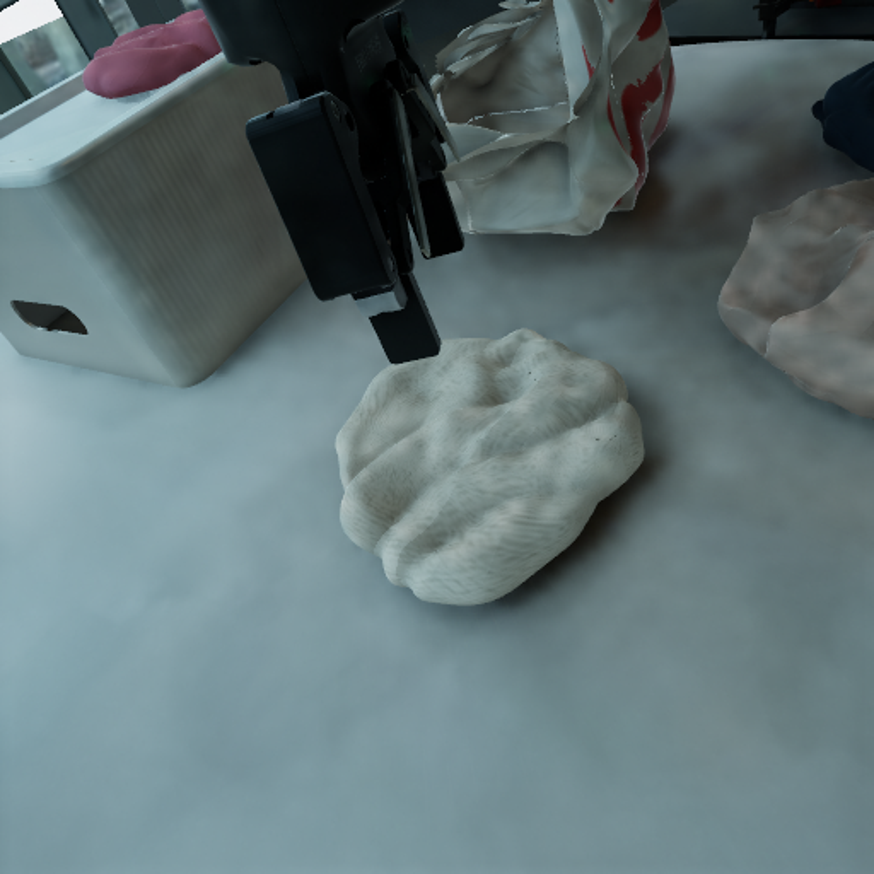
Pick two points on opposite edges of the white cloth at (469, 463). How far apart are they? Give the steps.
Real size ≈ 15.0 cm
Edge pixels: (377, 556), (580, 353)
Apparent size = sqrt((580 - 377)^2 + (556 - 353)^2) = 287 px
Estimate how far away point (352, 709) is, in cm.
28.1
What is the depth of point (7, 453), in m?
0.511
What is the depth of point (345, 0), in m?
0.206
